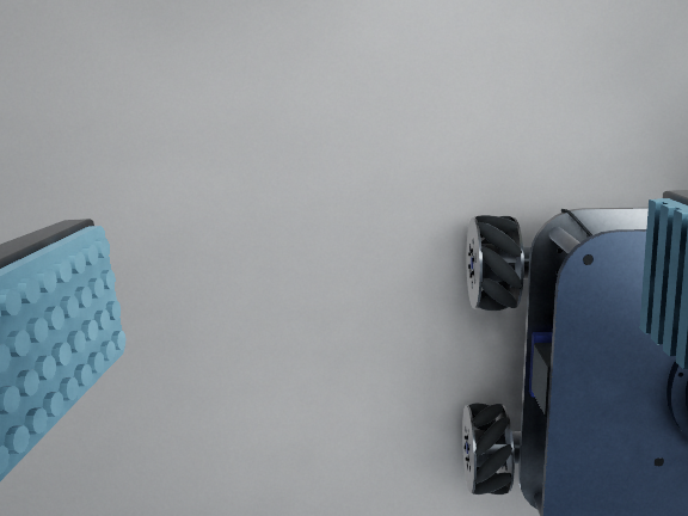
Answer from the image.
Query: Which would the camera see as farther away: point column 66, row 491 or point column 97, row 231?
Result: Point column 66, row 491.
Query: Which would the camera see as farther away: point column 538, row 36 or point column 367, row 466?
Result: Point column 367, row 466.
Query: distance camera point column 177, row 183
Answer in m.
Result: Close to 0.972 meters.
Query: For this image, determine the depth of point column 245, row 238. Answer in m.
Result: 0.989 meters or so.
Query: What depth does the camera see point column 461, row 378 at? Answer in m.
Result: That's 1.033 meters.
